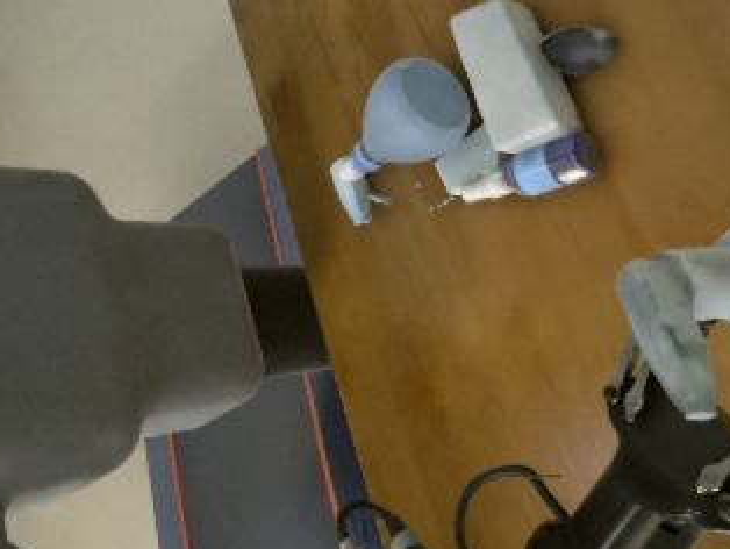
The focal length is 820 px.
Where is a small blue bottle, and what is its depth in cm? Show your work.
Pixel: (566, 159)
Edge pixels: (507, 179), (597, 149)
Apparent size = √((597 - 507)² + (179 - 149)²) = 95 px
Real size ≈ 7.5 cm
Distance from the camera = focal length × real size / apparent size = 820 × 7.5 / 95 = 64.7 cm
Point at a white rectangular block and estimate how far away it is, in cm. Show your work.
Pixel: (517, 108)
Edge pixels: (472, 87), (547, 60)
Apparent size = √((547 - 472)² + (87 - 60)²) = 80 px
Real size ≈ 6.6 cm
Distance from the camera = focal length × real size / apparent size = 820 × 6.6 / 80 = 67.7 cm
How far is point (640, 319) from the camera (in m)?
0.313
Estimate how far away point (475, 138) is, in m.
0.730
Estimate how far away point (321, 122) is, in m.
0.897
